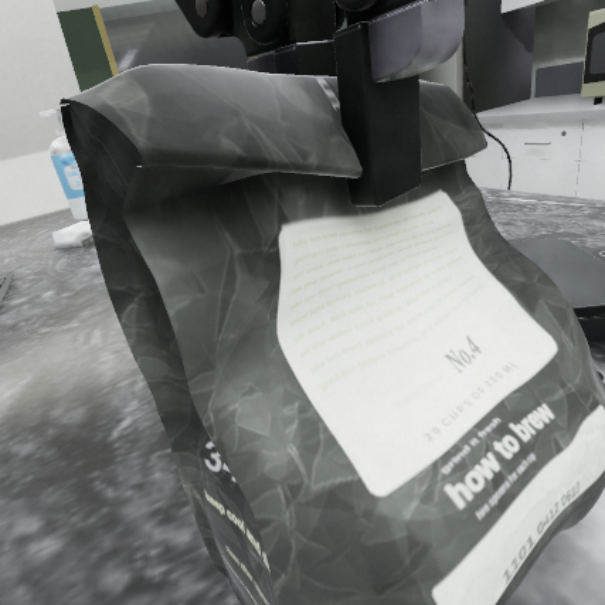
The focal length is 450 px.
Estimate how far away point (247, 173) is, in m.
0.09
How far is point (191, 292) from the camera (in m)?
0.09
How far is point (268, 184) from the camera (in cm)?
9.6
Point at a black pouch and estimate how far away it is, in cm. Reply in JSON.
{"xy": [306, 421], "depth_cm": 10.0}
